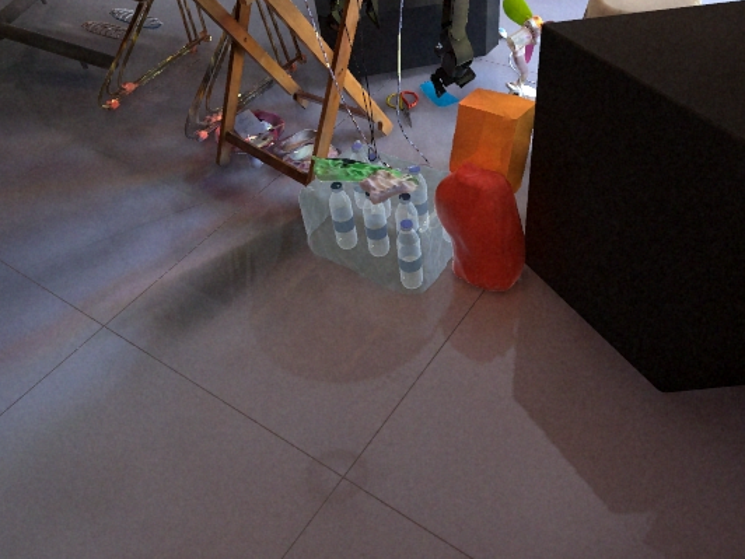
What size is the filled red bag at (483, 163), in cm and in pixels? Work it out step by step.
Real size ~ 44.8 cm
Edges: (475, 285), (488, 89)
Apparent size = sqrt((488 - 475)**2 + (285 - 89)**2) = 196 px
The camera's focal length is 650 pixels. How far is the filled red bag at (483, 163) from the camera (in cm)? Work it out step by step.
Depth = focal length * real size / apparent size = 650 * 44.8 / 196 = 148.6 cm
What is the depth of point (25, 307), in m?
1.679
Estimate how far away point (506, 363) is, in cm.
142.7
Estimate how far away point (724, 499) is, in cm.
118.6
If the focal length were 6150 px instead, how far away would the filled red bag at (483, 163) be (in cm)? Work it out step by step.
Depth = focal length * real size / apparent size = 6150 * 44.8 / 196 = 1405.7 cm
